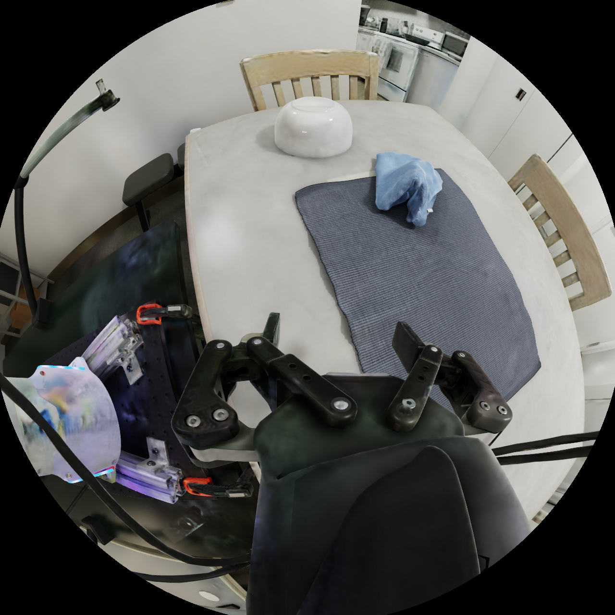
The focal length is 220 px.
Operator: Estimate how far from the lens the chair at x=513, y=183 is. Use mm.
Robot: About 341 millimeters.
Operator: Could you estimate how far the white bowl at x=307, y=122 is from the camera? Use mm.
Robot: About 262 millimeters.
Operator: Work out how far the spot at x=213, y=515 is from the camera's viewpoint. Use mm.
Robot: About 201 millimeters.
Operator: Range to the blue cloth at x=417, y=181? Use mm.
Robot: About 222 millimeters.
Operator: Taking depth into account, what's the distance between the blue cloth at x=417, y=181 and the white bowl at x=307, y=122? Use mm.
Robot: About 198 millimeters.
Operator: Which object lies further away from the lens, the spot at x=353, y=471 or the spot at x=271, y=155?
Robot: The spot at x=271, y=155.
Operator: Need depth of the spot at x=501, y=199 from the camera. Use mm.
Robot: About 321 millimeters.
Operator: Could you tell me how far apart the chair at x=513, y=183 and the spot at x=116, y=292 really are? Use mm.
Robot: About 971 millimeters.
